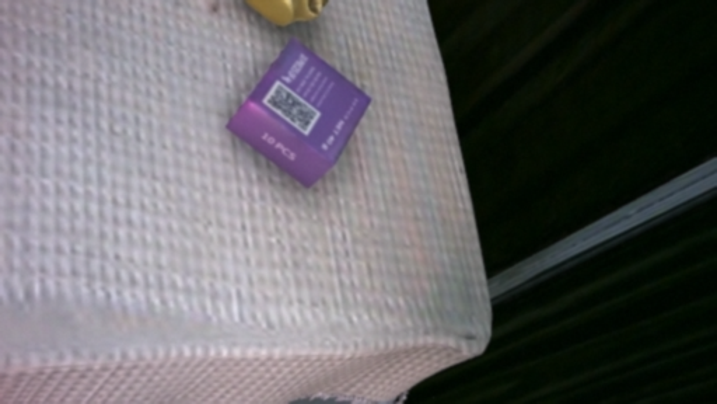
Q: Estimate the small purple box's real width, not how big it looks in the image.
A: 6.7 centimeters
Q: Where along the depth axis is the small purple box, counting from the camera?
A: 48.0 centimeters
